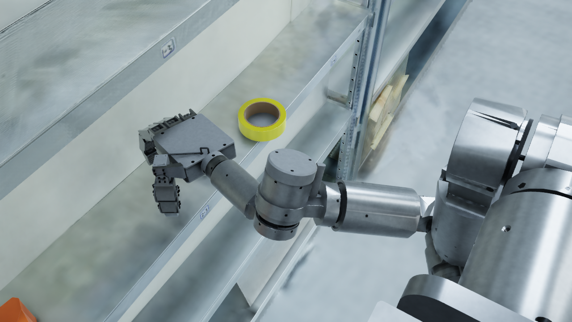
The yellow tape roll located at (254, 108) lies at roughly 45in from the camera.
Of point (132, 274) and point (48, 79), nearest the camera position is point (48, 79).
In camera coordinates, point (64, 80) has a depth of 24in.
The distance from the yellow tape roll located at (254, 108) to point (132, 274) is 18in.
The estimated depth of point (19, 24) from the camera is 27in.
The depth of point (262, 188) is 26in.
